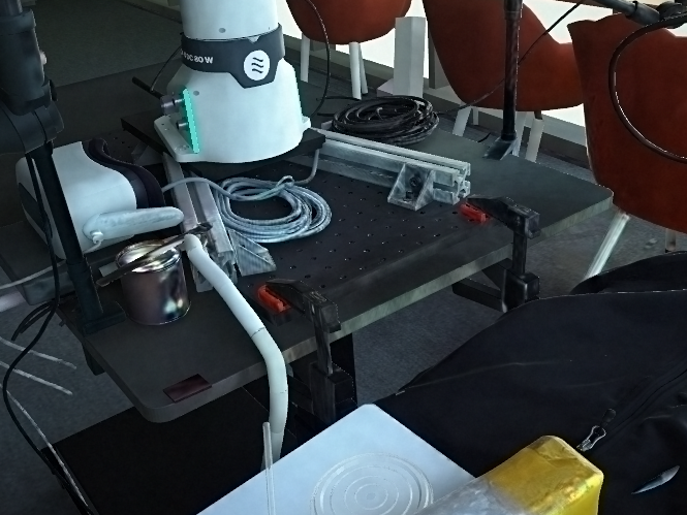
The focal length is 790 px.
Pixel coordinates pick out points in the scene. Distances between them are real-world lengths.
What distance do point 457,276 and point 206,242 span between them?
0.840ft

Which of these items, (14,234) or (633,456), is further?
(14,234)

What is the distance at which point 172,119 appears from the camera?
104.6 centimetres

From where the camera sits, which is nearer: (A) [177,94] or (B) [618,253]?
(A) [177,94]

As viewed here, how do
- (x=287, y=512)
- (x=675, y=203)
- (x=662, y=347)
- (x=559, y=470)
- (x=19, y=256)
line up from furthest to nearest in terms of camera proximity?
(x=675, y=203) → (x=19, y=256) → (x=662, y=347) → (x=287, y=512) → (x=559, y=470)

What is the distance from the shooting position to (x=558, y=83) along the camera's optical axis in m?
2.313

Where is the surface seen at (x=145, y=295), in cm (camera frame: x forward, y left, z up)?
(73.7, 18.5, -3.6)

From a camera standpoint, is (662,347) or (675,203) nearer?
(662,347)

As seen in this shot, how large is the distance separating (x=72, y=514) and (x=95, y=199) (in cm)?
104.9

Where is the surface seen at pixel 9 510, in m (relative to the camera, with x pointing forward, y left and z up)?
(1.634, 0.688, -0.522)

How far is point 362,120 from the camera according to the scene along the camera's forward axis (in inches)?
43.67

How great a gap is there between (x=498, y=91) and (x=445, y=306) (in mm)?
692

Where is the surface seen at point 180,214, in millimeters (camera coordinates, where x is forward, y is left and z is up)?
(828, 171, 45)

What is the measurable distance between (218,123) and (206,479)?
0.728 meters

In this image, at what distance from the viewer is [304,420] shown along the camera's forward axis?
1.067 metres

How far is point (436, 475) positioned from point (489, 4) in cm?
181.7

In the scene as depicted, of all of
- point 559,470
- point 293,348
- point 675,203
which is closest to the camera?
point 559,470

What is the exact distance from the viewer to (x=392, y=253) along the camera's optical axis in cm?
81.7

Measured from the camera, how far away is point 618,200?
6.674ft

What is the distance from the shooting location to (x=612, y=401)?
0.719 metres

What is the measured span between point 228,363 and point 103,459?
881 mm

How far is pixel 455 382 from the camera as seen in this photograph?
0.739m

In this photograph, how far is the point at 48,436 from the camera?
1.831 metres
